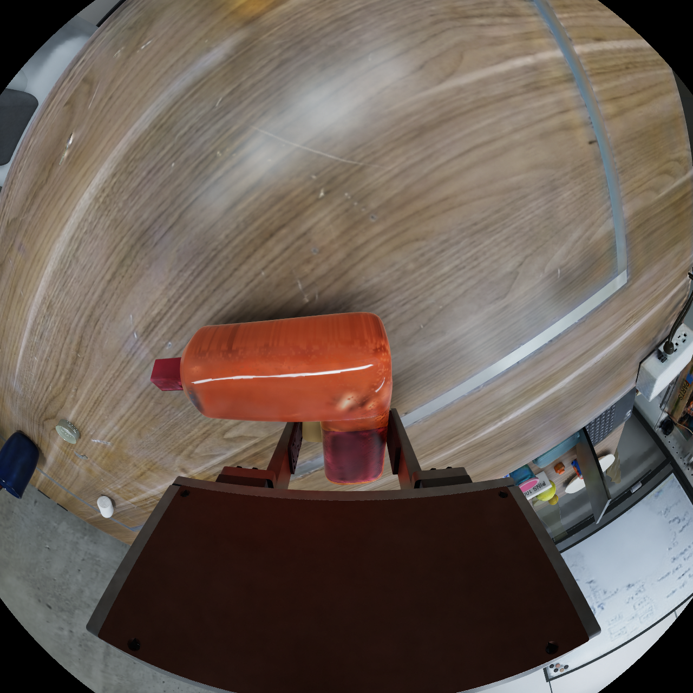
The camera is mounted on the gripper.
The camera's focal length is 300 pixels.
Prompt: In terms of distance to the camera, which is greater: the dark blue cup @ 30,451 or the transparent glass vessel @ 546,507?
Options: the dark blue cup | the transparent glass vessel
Response: the transparent glass vessel

Prompt: In terms of distance to the camera, which is greater: the point at 305,80 or the point at 423,201?
Options: the point at 305,80 | the point at 423,201
Response: the point at 423,201

Prompt: In terms of distance to the camera, which is greater: the point at 380,34 or the point at 178,272?
Options: the point at 380,34 | the point at 178,272
Response: the point at 178,272

Prompt: In terms of distance to the camera, which is greater: the point at 226,346 or the point at 99,240?
Options: the point at 99,240 | the point at 226,346
Response: the point at 99,240

Prompt: Looking at this photo, what's the depth of the point at 210,132?
Options: 5.5 inches | 3.7 inches | 2.5 inches
Response: 5.5 inches

Prompt: How far does the dark blue cup @ 30,451 sit from the transparent glass vessel @ 546,507?
Options: 76.3 inches | 51.6 inches
Response: 51.6 inches

